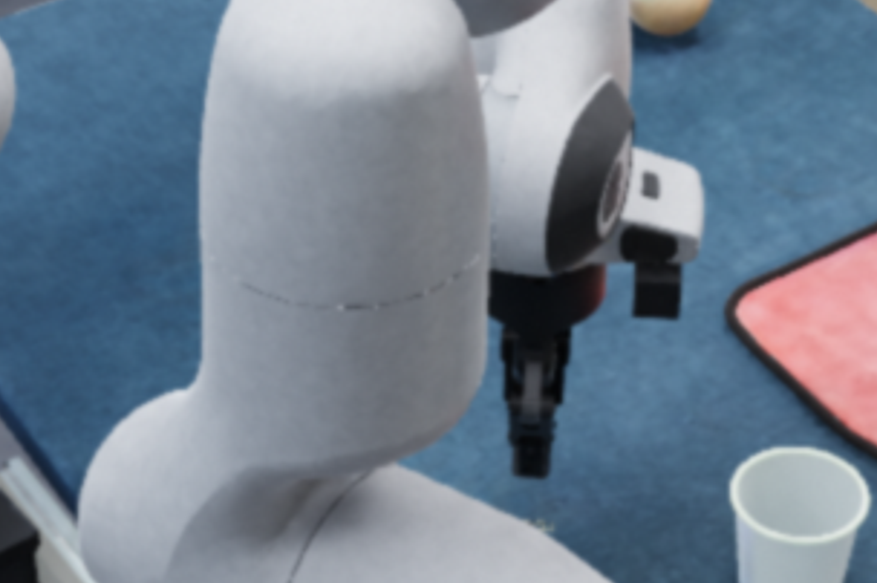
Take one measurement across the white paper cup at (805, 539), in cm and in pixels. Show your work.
True size ≈ 6.4 cm
Edge pixels: (738, 539), (853, 539)
Size in the image = 853 - 738 = 115 px
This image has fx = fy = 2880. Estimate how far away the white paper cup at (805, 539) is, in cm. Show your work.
Depth = focal length * true size / size in the image = 2880 * 6.4 / 115 = 160.3 cm
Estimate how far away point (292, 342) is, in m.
1.066
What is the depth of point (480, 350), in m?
1.111
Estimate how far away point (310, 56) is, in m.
1.008
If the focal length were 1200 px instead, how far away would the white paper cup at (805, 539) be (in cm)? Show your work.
Depth = focal length * true size / size in the image = 1200 * 6.4 / 115 = 66.8 cm
